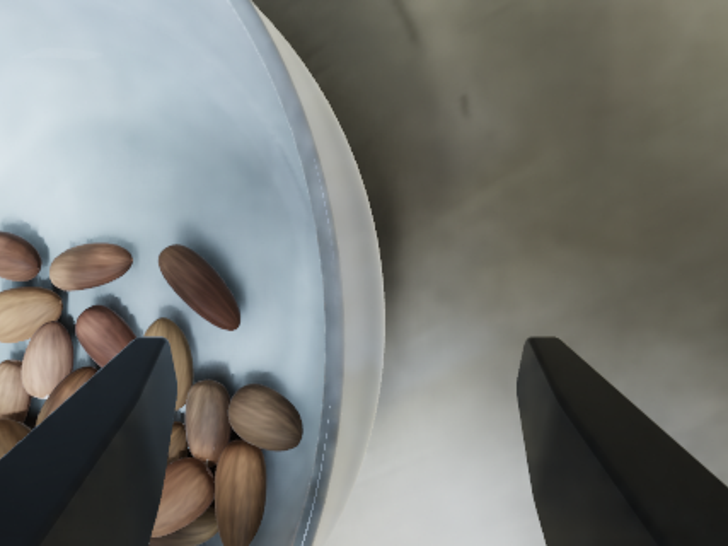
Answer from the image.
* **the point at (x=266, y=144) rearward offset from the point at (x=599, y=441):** 8.8 cm
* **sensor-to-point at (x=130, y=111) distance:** 17.7 cm
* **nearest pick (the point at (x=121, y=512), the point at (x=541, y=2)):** the point at (x=121, y=512)
